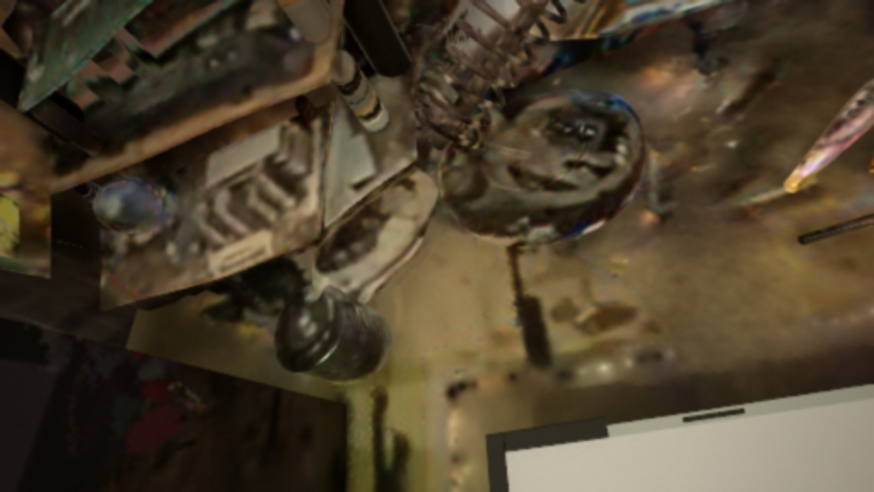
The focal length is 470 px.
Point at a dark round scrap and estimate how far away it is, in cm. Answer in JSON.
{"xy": [598, 152], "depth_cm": 22.4}
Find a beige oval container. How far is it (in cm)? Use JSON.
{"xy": [405, 212], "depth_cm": 23.8}
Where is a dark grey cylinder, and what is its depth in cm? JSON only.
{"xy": [345, 333], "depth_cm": 21.1}
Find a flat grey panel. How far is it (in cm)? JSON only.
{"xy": [369, 144], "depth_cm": 20.4}
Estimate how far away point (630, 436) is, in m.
0.14
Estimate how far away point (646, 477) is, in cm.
13.2
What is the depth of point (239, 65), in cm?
18.6
